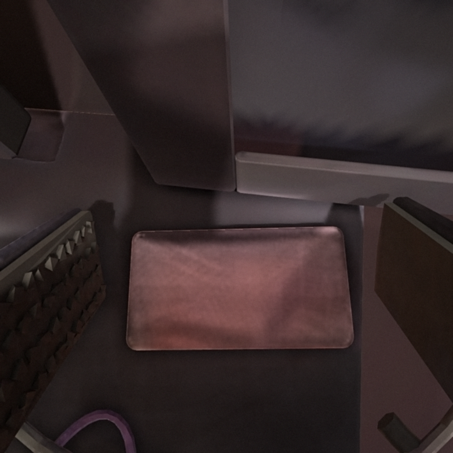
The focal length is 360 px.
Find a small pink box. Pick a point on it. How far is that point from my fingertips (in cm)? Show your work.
Where the fingertips would meet: pixel (236, 250), depth ≈ 9.3 cm
Small pink box: pixel (191, 298), depth ≈ 9.9 cm
Forward = object depth − fingertip depth = 9.9 − 9.3 = 0.6 cm
Right of the fingertips ≈ -1.2 cm
Down from the fingertips ≈ 1.4 cm
Distance = √(forward² + right² + down²) = √(0.6² + (-1.2)² + 1.4²) = 1.9 cm
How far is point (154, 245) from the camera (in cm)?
10.4
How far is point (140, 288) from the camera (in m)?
0.101
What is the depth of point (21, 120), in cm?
9.5
